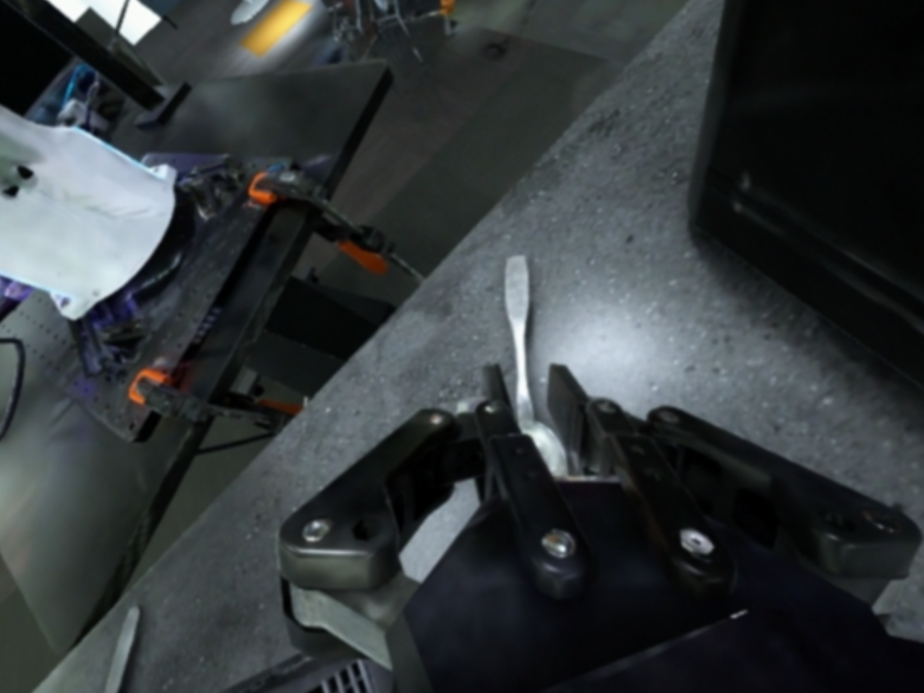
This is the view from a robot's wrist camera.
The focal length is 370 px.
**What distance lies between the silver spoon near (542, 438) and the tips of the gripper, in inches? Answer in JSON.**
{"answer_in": 2.3}

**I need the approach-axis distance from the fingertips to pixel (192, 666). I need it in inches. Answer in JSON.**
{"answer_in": 0.9}

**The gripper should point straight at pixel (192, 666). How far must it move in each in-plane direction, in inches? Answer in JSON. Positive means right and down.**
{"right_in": -7.8, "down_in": 8.0}

